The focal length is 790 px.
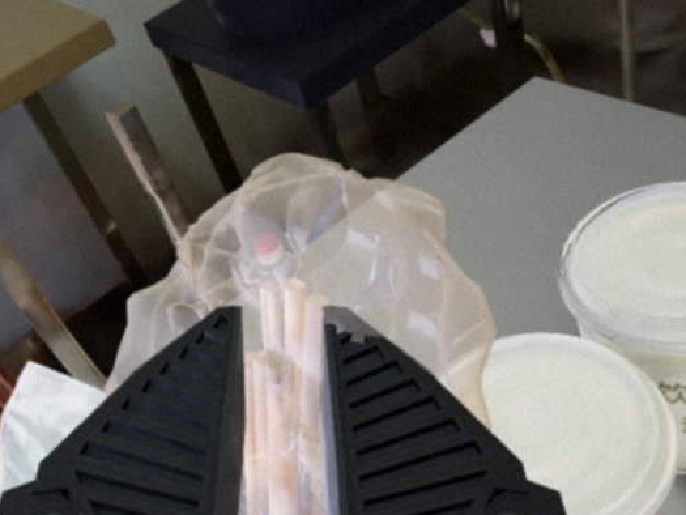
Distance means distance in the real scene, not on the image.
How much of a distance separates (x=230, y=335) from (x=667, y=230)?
0.729 feet

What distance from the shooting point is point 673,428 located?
241 mm

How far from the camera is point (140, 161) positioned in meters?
1.085

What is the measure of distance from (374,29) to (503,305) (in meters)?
0.840

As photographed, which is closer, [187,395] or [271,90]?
[187,395]

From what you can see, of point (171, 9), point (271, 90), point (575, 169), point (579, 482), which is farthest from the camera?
point (171, 9)

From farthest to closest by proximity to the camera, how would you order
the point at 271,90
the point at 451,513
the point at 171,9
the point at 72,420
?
the point at 171,9, the point at 271,90, the point at 72,420, the point at 451,513

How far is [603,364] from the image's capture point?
26.4 cm

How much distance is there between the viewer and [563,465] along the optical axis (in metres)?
0.239

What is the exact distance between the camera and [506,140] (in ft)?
1.805

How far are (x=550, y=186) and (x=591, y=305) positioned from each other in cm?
22.9

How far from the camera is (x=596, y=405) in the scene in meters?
0.252

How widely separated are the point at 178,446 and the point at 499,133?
48.0 cm

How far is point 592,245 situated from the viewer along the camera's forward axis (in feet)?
1.008

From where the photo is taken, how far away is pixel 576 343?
269mm

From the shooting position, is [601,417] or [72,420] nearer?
[601,417]

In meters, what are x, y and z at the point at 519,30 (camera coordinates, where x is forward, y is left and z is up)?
(1.397, -0.299, 0.385)

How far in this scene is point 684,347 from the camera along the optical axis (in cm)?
26.7

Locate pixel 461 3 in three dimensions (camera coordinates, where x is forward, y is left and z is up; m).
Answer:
(1.275, -0.184, 0.396)

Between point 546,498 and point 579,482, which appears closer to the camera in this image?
point 546,498

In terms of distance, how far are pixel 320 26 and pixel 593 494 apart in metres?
1.114

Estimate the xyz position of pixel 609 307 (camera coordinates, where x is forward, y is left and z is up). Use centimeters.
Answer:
(27.8, -9.1, -1.8)
